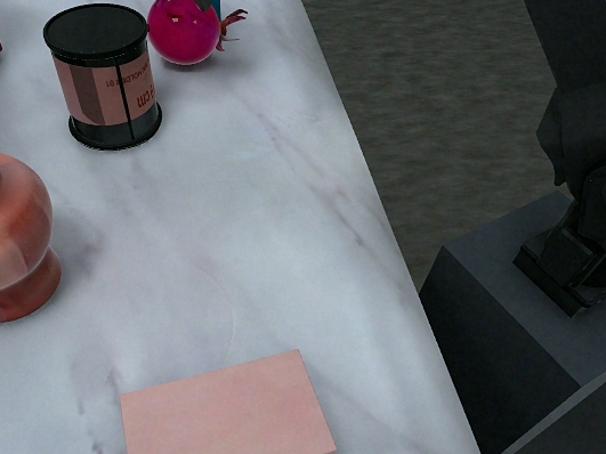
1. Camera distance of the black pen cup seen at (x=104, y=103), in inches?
17.4
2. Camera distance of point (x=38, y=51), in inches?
22.6
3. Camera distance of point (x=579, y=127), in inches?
12.6
